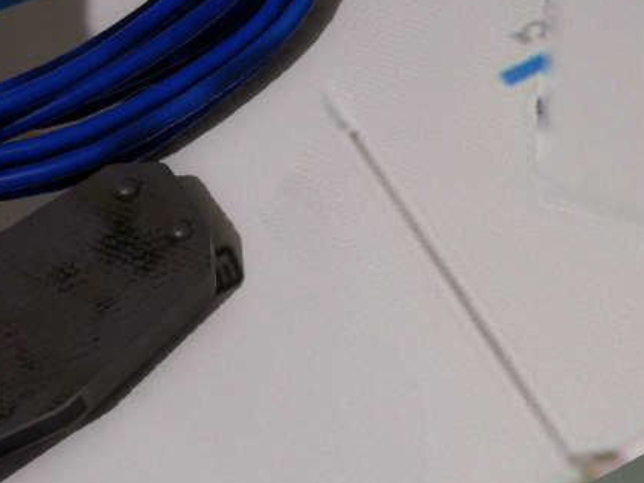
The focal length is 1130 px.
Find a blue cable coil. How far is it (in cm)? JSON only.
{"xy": [174, 46], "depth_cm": 32.9}
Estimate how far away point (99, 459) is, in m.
0.288
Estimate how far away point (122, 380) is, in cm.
29.5
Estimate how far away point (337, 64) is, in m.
0.354
